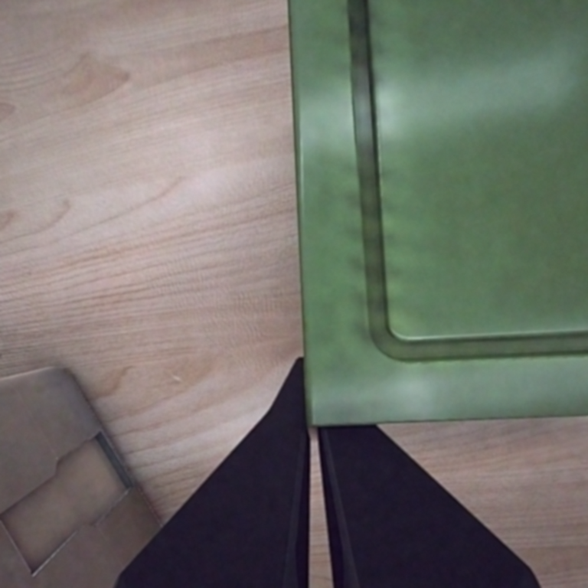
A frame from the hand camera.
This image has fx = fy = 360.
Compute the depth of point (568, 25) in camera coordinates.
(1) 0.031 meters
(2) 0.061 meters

2

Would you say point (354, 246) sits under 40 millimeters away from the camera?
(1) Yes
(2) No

2

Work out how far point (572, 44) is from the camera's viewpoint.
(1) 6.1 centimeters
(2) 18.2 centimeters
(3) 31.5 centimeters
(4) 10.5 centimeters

1

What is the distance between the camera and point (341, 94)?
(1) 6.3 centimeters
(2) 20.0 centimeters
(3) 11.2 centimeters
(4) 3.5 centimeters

1

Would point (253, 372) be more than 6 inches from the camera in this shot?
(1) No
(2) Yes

2

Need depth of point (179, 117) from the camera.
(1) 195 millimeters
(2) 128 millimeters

1

